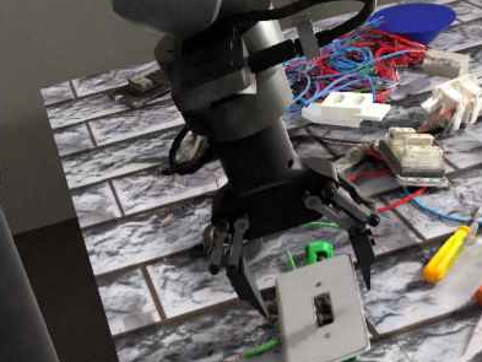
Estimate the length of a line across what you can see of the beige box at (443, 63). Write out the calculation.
Real size ~ 5.8 cm
Edge pixels: (423, 60), (468, 68)
Size in pixels = sqrt((468 - 423)**2 + (68 - 60)**2) = 46 px
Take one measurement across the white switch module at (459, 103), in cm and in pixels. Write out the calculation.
Real size ~ 5.8 cm
Edge pixels: (450, 79), (468, 125)
Size in pixels = sqrt((468 - 450)**2 + (125 - 79)**2) = 49 px
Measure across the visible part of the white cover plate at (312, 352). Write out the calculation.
Real size ~ 6.8 cm
Edge pixels: (279, 324), (362, 306)
Size in pixels = sqrt((362 - 279)**2 + (324 - 306)**2) = 85 px
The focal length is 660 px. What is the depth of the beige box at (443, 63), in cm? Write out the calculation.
Depth = focal length * real size / size in pixels = 660 * 5.8 / 46 = 83.2 cm
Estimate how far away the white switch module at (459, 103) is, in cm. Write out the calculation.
Depth = focal length * real size / size in pixels = 660 * 5.8 / 49 = 78.1 cm
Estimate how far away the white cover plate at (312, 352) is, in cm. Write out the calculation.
Depth = focal length * real size / size in pixels = 660 * 6.8 / 85 = 52.8 cm
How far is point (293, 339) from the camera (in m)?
0.521
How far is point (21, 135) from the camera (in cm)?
196.3
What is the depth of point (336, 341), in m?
0.500
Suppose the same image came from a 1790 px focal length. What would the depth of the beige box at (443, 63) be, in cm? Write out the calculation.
Depth = focal length * real size / size in pixels = 1790 * 5.8 / 46 = 225.7 cm
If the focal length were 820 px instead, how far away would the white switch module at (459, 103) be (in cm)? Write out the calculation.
Depth = focal length * real size / size in pixels = 820 * 5.8 / 49 = 97.1 cm
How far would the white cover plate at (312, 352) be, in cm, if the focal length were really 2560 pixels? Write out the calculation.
Depth = focal length * real size / size in pixels = 2560 * 6.8 / 85 = 204.8 cm
